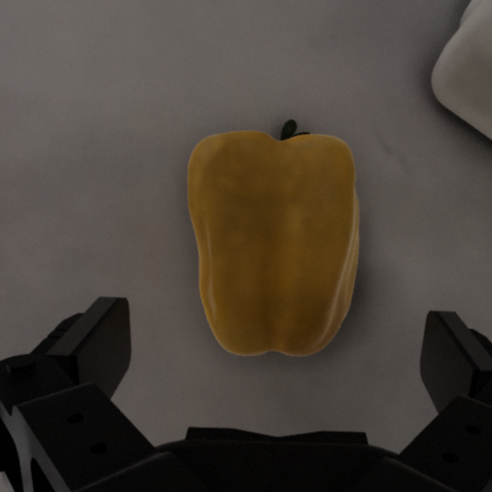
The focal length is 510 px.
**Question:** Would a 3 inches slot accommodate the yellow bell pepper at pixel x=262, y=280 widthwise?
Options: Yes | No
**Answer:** Yes

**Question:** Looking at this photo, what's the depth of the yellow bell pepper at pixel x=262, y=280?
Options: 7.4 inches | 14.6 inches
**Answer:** 7.4 inches

